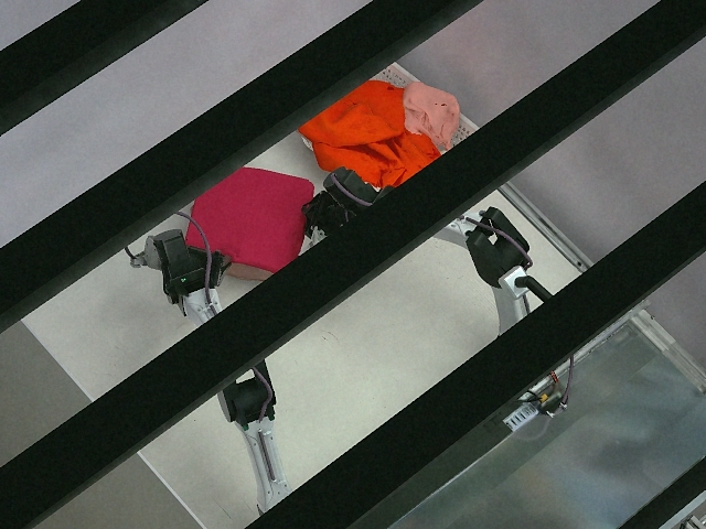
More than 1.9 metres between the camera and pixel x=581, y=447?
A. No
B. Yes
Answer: B.
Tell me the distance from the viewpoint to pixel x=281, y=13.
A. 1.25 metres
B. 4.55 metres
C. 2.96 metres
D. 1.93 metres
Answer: B.
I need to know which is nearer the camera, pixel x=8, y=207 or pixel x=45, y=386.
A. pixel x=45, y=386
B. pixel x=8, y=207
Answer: A.
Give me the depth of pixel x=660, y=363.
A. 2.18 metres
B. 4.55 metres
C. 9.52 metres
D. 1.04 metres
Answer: B.
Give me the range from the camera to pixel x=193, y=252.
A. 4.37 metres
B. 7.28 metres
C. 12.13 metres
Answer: A.
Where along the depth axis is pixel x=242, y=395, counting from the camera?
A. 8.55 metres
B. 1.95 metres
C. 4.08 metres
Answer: C.
